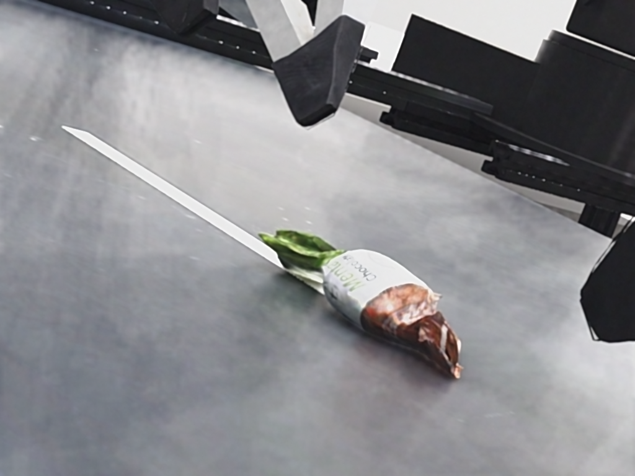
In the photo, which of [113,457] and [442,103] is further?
[442,103]

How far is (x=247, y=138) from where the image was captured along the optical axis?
0.617 m

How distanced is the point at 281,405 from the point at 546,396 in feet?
0.336

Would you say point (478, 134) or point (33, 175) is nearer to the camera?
point (33, 175)

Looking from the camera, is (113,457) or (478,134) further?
(478,134)

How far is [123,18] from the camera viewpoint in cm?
88.7

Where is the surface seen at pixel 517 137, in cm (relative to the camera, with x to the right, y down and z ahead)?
(12.5, -6.3, 102.1)

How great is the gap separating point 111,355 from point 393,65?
900 millimetres

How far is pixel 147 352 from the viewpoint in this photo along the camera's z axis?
11.17 inches

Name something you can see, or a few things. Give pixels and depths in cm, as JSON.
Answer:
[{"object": "candy", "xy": [361, 276], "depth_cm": 36.4}]

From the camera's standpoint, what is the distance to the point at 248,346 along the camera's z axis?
31.3cm

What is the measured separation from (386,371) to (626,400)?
87mm

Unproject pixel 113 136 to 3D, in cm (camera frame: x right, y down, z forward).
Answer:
(-6.3, -3.2, 50.4)

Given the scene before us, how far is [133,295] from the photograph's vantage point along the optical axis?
31.9 centimetres

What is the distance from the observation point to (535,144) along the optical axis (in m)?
1.014

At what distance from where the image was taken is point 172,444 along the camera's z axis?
241mm

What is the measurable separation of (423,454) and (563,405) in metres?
0.087

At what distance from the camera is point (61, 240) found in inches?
13.46
